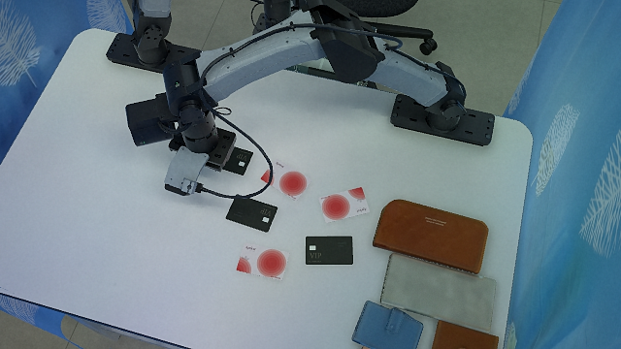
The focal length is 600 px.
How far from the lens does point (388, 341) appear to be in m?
1.000

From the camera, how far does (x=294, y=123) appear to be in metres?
1.209

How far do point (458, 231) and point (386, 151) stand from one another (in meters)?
0.212

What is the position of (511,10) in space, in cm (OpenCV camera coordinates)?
(77.0, -62.9, 227.8)

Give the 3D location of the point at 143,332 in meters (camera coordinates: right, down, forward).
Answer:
(-0.289, 0.272, 1.027)

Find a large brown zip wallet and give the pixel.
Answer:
[445,230]

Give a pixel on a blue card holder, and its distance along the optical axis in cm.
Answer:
[378, 330], 100.9 cm

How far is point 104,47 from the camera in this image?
1309mm

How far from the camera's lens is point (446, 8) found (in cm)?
229.1

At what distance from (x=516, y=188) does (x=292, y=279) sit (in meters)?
0.458

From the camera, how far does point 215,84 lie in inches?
33.43

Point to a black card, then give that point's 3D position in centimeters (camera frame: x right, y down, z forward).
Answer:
(322,248), at (2.2, 13.5, 108.5)

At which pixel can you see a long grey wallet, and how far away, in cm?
(436, 288), 103.6 cm

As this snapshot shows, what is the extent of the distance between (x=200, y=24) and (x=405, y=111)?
4.366 ft

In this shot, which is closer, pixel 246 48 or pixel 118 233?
pixel 246 48

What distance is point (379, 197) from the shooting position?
3.709 feet

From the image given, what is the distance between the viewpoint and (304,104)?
122.9 centimetres

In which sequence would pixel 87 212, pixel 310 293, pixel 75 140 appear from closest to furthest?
1. pixel 310 293
2. pixel 87 212
3. pixel 75 140

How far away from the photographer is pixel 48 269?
108.3 cm

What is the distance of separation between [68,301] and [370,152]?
2.034 ft
